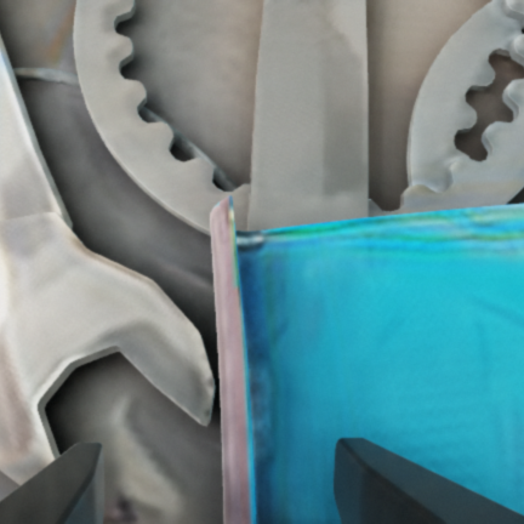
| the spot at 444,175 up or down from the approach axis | up |
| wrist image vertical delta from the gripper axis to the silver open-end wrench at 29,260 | 2.7 cm up |
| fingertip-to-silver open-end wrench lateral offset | 3.6 cm left |
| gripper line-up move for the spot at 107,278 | 2.0 cm left and 2.4 cm up |
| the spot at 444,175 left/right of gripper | right |
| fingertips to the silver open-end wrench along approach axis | 3.8 cm |
